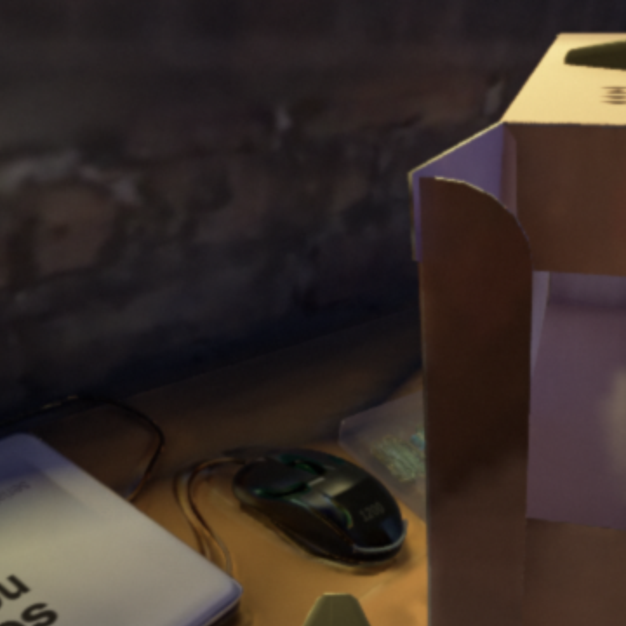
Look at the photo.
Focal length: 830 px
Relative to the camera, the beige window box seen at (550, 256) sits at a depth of 12.8 centimeters.
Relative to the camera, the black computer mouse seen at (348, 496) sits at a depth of 52.7 centimeters.
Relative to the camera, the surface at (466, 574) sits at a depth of 11.2 centimeters.
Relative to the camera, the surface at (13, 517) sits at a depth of 48.7 centimeters.
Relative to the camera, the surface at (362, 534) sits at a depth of 51.2 centimeters.
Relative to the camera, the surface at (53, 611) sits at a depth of 43.1 centimeters.
